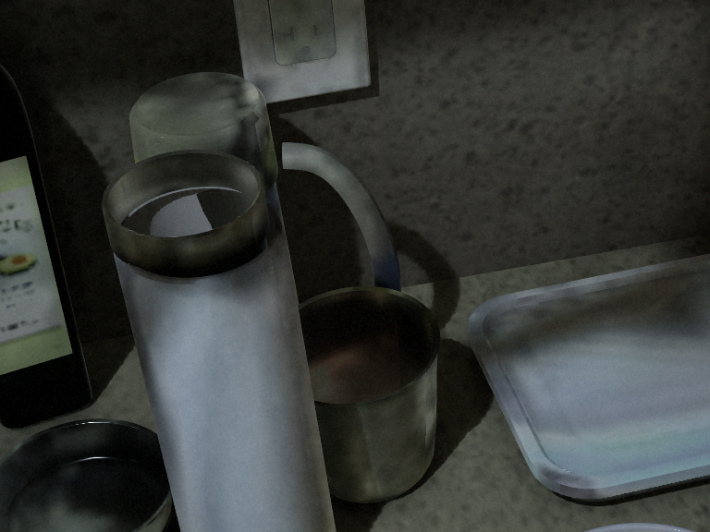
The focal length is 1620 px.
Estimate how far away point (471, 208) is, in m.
0.971
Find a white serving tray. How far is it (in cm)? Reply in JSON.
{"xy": [583, 349], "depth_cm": 90.2}
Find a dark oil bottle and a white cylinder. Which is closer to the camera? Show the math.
Dark oil bottle: pixel (1, 258), depth ≈ 84.5 cm
White cylinder: pixel (218, 266), depth ≈ 67.6 cm
Depths: 67.6 < 84.5
Closer to the camera: white cylinder
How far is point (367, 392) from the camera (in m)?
0.891
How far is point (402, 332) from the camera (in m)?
0.866
